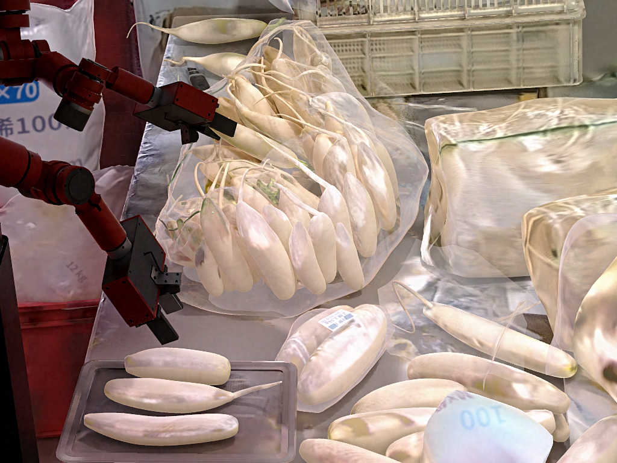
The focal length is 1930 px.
point (308, 11) distance from viewpoint: 12.5 ft
nearest to cam (point (162, 287)|point (302, 128)): Point (162, 287)
measured depth of point (540, 372): 10.1 ft
point (96, 72) range from camera: 11.0 ft
distance from camera to point (35, 37): 14.2 ft
camera depth of point (29, 176): 8.9 ft
distance from point (540, 372) to point (35, 37): 5.6 ft
3D dist point (308, 11) to point (96, 72): 2.1 ft
